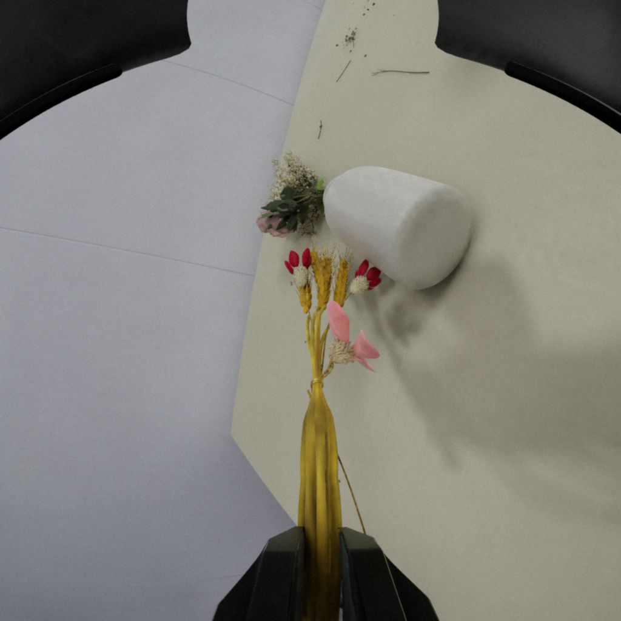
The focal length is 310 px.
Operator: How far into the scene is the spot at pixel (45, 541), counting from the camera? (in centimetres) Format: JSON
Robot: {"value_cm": 38.3}
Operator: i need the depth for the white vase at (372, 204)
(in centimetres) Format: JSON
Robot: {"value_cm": 20.0}
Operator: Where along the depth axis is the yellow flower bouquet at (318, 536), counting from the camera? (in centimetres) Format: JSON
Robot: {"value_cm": 7.4}
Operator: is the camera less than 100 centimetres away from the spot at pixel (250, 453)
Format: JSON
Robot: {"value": true}
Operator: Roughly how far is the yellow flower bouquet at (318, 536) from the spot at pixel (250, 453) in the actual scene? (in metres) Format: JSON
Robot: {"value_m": 0.475}
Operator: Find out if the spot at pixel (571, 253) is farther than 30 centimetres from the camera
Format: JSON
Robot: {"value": false}
